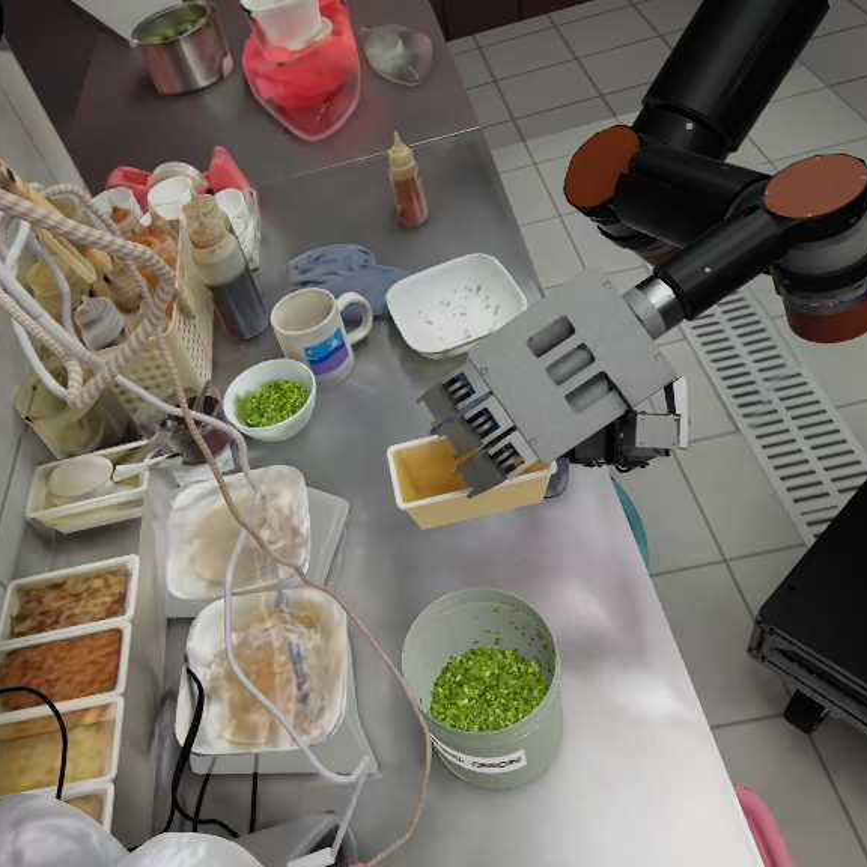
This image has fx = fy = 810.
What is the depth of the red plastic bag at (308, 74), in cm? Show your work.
Real size ≈ 20.2 cm
Opposite edges: (258, 100), (356, 51)
Size in pixels = √((356 − 258)² + (100 − 51)²) = 110 px
Distance from the camera = focal length × real size ÷ size in pixels = 810 × 20.2 ÷ 110 = 148.7 cm
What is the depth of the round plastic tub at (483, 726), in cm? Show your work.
Real size ≈ 15.7 cm
Opposite edges: (449, 593), (534, 777)
Size in pixels = √((534 − 449)² + (777 − 593)²) = 203 px
Distance from the camera = focal length × real size ÷ size in pixels = 810 × 15.7 ÷ 203 = 62.6 cm
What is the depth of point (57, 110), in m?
1.752
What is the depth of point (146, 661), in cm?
75.1
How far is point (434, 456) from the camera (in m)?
0.737
